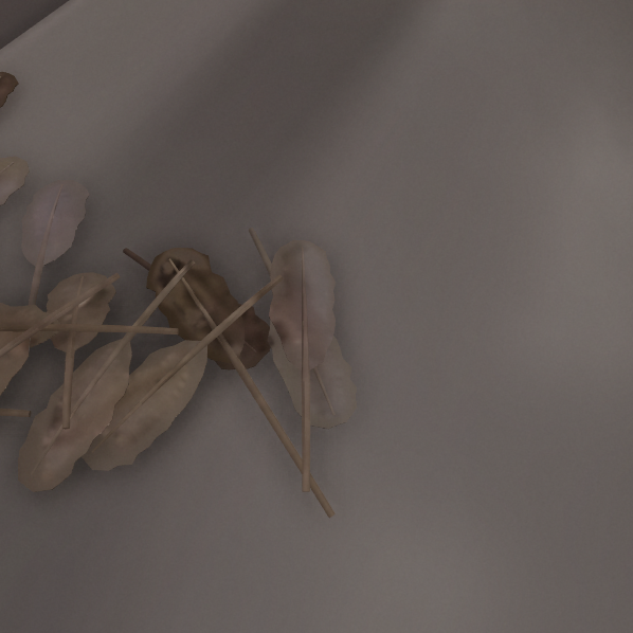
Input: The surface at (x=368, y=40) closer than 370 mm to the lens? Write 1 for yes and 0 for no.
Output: 1
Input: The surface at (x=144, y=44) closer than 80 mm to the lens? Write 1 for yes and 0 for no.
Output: 0
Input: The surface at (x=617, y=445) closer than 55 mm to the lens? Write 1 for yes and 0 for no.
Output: 0
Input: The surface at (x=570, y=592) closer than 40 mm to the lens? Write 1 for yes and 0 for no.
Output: 0
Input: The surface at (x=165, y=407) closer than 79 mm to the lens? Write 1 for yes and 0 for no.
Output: 0
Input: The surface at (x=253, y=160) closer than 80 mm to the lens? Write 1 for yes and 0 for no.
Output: 0
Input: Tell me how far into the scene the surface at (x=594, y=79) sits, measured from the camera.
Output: ~186 mm
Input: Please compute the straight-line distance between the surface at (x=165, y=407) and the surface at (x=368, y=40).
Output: ~153 mm
